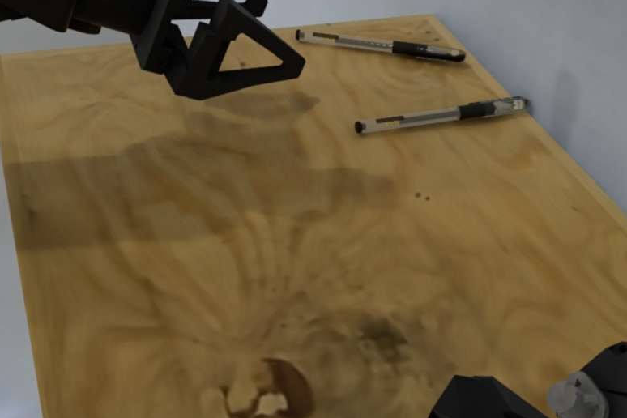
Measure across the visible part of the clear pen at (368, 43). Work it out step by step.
Real size ≈ 10.6 cm
Edges: (295, 34), (417, 49)
Size in the image = √((417 - 295)² + (49 - 34)²) = 123 px
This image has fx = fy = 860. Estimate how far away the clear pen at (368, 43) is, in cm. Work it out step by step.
Distance from the camera = focal length · real size / size in the image = 860 · 10.6 / 123 = 74.1 cm
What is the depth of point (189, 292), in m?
0.498
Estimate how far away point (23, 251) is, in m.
0.509
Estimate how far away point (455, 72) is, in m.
0.733
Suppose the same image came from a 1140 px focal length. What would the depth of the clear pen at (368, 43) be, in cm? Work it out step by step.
Distance from the camera = focal length · real size / size in the image = 1140 · 10.6 / 123 = 98.2 cm
